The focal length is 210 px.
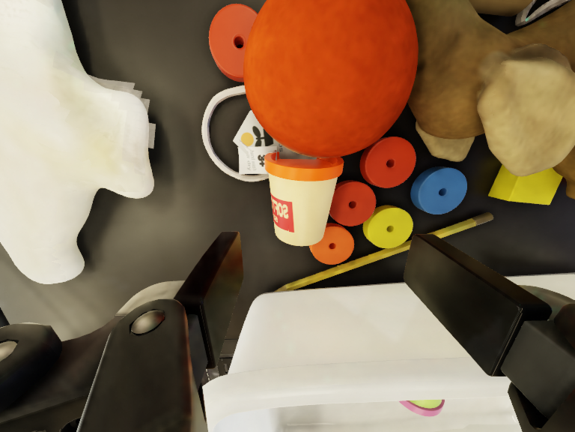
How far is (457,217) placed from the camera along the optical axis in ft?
0.566

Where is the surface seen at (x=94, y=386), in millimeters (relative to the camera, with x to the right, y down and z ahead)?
(-25, 22, 27)

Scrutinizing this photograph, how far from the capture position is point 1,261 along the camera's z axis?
0.185 meters

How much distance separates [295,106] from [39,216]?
168 millimetres

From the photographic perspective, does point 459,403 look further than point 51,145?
Yes

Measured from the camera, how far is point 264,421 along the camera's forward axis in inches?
8.54

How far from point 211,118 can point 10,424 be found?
152 millimetres

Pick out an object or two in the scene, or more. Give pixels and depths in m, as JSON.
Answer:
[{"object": "blue disc", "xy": [452, 184], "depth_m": 0.152}, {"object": "yellow disc", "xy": [394, 232], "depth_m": 0.165}, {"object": "cream tub", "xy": [295, 201], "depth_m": 0.122}, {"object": "plush toy", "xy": [308, 70], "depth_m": 0.075}, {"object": "red disc", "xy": [390, 167], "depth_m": 0.148}]

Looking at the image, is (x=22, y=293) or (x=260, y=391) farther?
(x=22, y=293)

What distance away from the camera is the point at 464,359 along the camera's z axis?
9.9 cm

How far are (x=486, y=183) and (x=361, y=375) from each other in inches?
6.74

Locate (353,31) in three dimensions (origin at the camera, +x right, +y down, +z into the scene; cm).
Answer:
(2.2, -6.2, 6.9)

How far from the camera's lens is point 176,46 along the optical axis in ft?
0.426

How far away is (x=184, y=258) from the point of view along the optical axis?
18.5 centimetres

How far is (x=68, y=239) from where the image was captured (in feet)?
0.502

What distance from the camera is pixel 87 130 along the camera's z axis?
11.7 cm

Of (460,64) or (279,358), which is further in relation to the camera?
(279,358)

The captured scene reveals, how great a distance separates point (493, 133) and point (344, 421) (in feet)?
1.132
